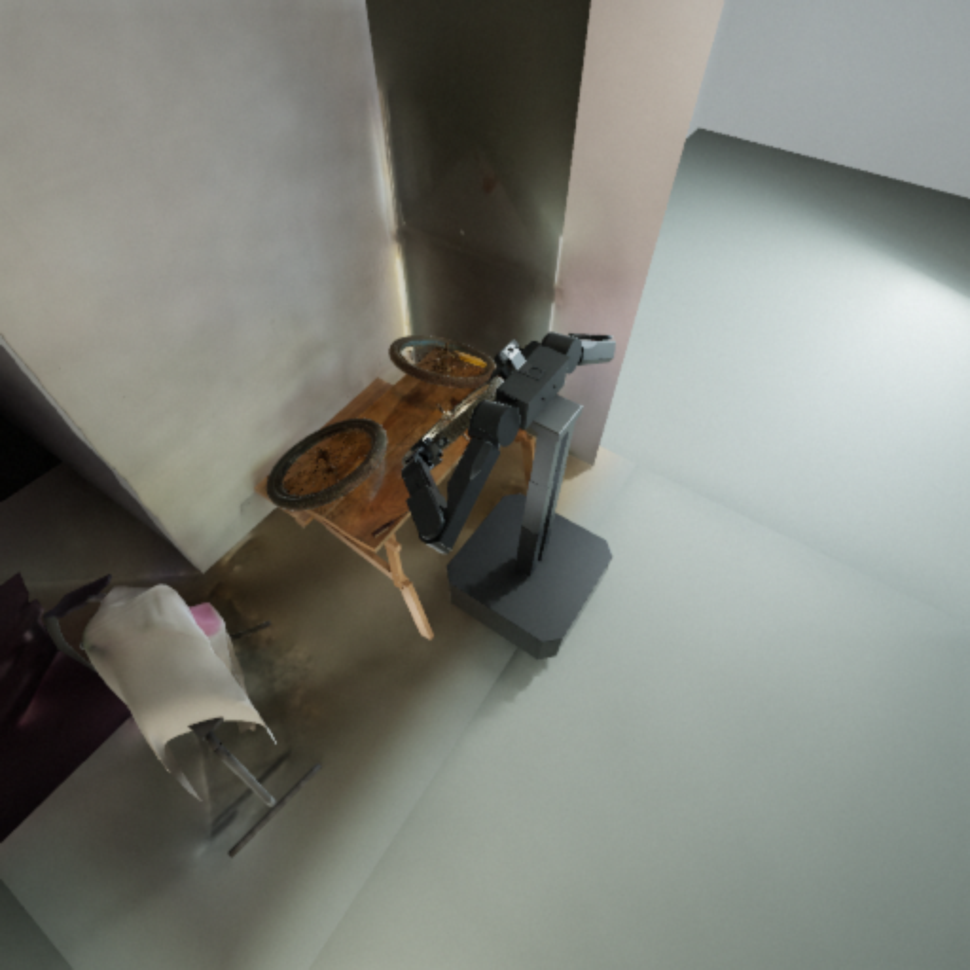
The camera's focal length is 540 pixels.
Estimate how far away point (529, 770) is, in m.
2.19
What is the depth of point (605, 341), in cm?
201.7
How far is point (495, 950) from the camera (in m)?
1.86
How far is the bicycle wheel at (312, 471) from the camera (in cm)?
201.4
